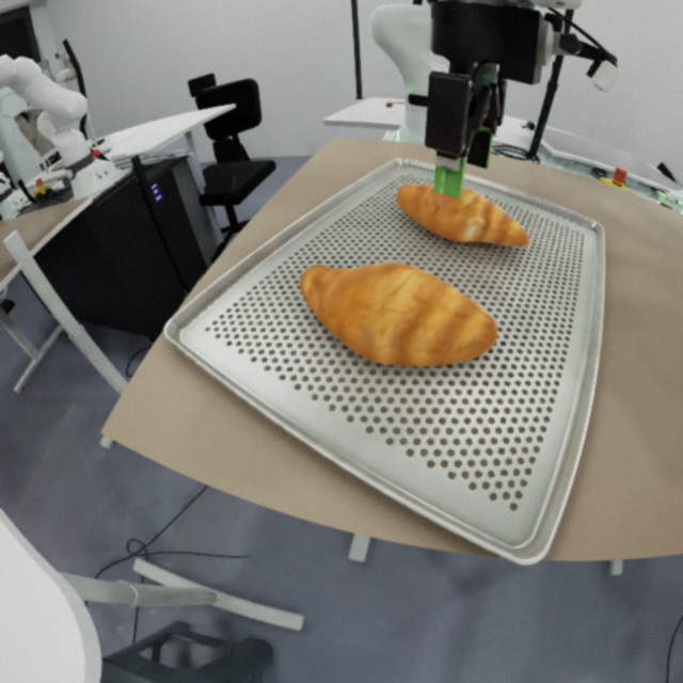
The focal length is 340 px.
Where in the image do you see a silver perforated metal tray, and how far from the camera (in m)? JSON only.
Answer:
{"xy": [430, 486], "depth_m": 0.173}

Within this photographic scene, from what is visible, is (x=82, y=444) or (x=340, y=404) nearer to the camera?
(x=340, y=404)

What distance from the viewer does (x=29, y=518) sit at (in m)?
0.877

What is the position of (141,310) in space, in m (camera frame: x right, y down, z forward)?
(-0.840, -0.132, 1.255)

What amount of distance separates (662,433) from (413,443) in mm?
202

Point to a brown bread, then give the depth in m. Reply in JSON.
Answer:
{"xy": [462, 226], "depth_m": 0.286}

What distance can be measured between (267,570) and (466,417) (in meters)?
0.959

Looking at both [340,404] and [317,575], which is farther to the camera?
[317,575]

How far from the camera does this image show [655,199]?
0.716 meters

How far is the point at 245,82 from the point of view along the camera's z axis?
57.90 inches

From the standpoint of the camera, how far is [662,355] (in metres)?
0.212

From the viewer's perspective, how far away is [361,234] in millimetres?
336

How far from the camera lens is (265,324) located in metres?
0.260

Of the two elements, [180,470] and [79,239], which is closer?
[180,470]

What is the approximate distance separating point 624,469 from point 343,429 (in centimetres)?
19.6

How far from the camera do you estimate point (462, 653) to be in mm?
634

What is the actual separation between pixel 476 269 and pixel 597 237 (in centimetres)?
20.5

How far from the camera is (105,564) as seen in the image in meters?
0.814

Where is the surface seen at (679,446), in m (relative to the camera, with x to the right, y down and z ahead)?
(0.259, 0.080, 0.159)
